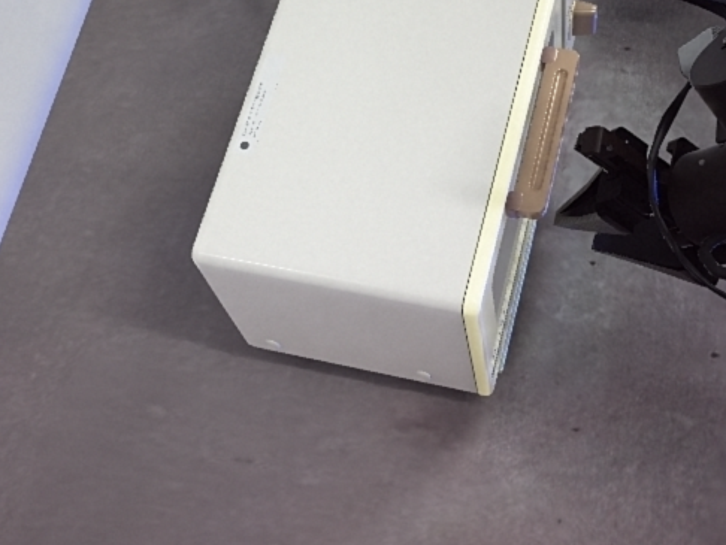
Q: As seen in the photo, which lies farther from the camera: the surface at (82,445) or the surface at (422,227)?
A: surface at (82,445)
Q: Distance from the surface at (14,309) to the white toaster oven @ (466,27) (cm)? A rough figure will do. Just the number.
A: 49
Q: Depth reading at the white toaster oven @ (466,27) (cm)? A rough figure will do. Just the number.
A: 84
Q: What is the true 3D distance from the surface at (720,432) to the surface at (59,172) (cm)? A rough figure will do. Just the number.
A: 64
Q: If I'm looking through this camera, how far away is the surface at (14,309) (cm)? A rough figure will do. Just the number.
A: 105
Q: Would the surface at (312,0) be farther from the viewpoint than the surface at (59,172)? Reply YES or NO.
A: NO
